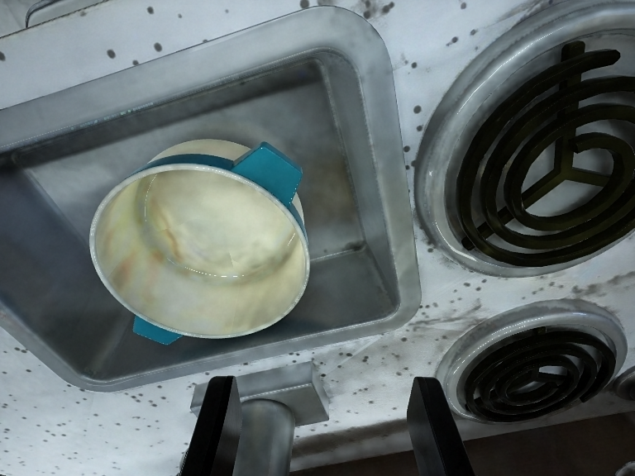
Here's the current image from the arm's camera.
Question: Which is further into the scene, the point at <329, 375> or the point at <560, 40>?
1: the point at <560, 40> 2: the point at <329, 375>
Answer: 2

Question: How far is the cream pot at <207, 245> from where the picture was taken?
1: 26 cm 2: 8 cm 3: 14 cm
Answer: 1

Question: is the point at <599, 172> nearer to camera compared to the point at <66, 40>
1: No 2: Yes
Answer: 1

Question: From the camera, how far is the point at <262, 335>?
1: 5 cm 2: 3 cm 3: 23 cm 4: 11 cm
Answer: 3

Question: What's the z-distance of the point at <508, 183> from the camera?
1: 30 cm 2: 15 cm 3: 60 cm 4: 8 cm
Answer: 2

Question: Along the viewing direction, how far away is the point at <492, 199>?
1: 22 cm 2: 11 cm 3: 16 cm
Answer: 3

